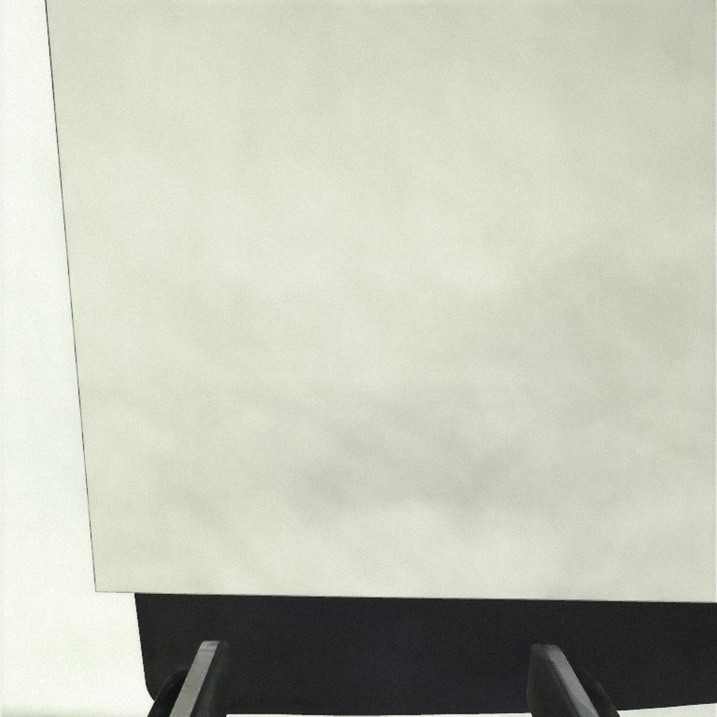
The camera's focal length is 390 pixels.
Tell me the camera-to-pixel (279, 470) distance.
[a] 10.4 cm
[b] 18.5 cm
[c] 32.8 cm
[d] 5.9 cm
a
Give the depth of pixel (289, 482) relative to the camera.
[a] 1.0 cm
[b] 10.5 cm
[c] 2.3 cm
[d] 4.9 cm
b
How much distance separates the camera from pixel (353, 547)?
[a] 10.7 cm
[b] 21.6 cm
a
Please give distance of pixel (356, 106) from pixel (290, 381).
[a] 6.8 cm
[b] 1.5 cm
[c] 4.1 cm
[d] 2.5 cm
a
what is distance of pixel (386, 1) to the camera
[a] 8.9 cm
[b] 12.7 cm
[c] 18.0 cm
a
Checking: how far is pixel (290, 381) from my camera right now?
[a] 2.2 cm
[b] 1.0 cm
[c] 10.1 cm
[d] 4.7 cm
c
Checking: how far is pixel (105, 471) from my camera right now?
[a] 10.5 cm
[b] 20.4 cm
a
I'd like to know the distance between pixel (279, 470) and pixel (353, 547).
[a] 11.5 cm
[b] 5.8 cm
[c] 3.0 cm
c
